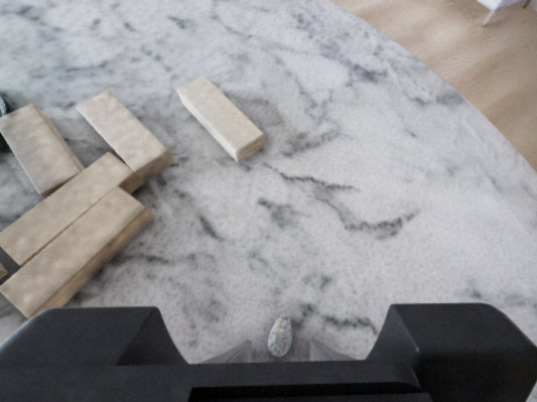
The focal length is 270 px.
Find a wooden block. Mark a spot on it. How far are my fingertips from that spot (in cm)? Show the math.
Where the fingertips would meet: pixel (281, 346), depth ≈ 14.5 cm
Wooden block: pixel (81, 245), depth ≈ 15.1 cm
Ahead = object depth - fingertip depth = 15.1 - 14.5 = 0.6 cm
Right of the fingertips ≈ -11.2 cm
Down from the fingertips ≈ -5.3 cm
Distance = √(ahead² + right² + down²) = √(0.6² + (-11.2)² + (-5.3)²) = 12.4 cm
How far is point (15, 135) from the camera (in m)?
0.178
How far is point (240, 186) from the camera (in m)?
0.191
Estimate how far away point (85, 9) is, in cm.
26.2
